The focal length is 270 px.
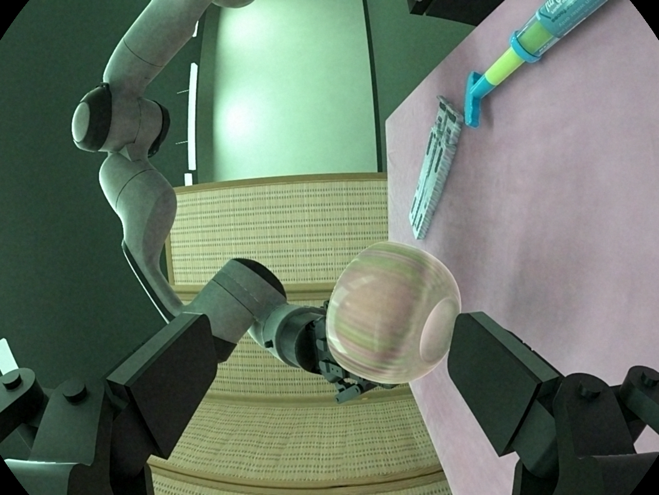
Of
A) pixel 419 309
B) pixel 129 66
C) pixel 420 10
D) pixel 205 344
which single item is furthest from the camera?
pixel 420 10

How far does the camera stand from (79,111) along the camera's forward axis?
0.831 feet

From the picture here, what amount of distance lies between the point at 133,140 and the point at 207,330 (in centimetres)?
48.3

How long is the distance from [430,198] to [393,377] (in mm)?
339

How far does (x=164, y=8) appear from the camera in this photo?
236 mm

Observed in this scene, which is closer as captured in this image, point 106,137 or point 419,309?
point 419,309

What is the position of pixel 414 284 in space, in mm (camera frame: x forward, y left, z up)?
(165, -54, -24)

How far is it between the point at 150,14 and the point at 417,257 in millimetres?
513

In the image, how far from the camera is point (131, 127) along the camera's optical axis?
0.340 metres

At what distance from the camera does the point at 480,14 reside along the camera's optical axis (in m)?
0.296

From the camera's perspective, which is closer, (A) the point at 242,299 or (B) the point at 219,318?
(B) the point at 219,318

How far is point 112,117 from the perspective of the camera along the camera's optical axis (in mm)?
296

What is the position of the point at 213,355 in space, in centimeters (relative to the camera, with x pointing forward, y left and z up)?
(7.1, 3.5, -3.2)

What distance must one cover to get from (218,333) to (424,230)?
0.405m

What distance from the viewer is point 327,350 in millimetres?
273

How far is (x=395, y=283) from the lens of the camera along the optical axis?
167mm

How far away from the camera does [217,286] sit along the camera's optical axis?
360mm
